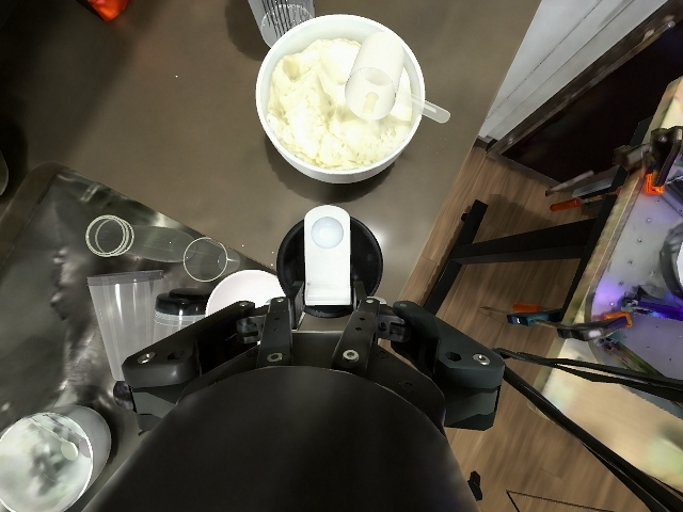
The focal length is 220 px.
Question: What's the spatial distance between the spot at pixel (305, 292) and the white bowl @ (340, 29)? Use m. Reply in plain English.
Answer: My estimate is 0.271 metres.

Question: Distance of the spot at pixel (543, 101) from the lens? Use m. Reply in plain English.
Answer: About 0.861 metres from the camera.

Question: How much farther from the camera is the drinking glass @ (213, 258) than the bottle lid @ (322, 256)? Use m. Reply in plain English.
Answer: Approximately 0.283 metres.

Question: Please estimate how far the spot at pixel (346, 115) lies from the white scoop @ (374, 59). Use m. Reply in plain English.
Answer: About 0.059 metres.

